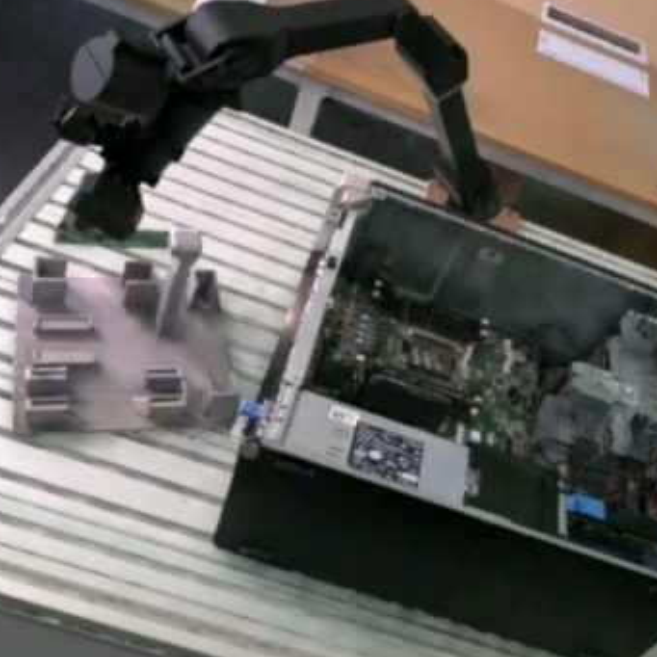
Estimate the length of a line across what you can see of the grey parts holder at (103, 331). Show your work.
Real size ~ 21.9 cm
Opposite edges: (15, 336), (225, 326)
Size in the image = sqrt((225 - 15)**2 + (336 - 326)**2) = 210 px
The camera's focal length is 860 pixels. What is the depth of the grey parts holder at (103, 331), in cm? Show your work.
Depth = focal length * real size / size in the image = 860 * 21.9 / 210 = 89.7 cm
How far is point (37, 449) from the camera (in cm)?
82.0
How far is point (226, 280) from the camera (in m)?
1.068
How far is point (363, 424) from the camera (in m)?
0.762
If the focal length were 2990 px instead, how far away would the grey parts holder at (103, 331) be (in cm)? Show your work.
Depth = focal length * real size / size in the image = 2990 * 21.9 / 210 = 311.8 cm
